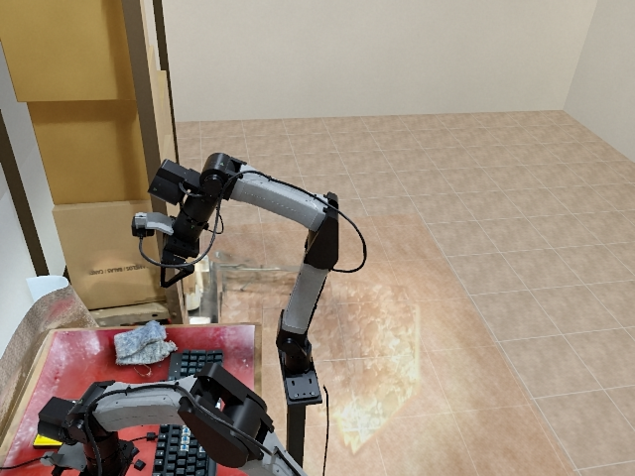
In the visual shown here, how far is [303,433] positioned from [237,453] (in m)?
0.724

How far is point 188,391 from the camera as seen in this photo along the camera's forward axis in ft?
2.593

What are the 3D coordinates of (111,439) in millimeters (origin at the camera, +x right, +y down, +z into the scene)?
(-341, 334, 921)

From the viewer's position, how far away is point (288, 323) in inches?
47.79

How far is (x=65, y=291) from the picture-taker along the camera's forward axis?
1387 millimetres

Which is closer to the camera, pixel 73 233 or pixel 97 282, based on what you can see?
pixel 73 233

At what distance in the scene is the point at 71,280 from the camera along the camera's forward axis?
1.488m

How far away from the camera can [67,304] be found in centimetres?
141.5

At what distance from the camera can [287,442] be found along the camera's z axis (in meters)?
1.512

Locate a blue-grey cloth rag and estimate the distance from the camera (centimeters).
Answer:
[127,348], 134.2 centimeters

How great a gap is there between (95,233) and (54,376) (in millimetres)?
360

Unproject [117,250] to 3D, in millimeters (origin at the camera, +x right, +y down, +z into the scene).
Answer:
(-528, 33, 1469)

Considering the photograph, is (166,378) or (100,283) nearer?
(166,378)

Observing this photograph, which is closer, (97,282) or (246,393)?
(246,393)

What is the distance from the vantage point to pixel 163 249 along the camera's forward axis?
3.491 ft

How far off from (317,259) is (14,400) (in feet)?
2.577

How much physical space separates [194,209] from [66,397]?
1.868ft

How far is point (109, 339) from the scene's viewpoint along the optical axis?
1404 millimetres
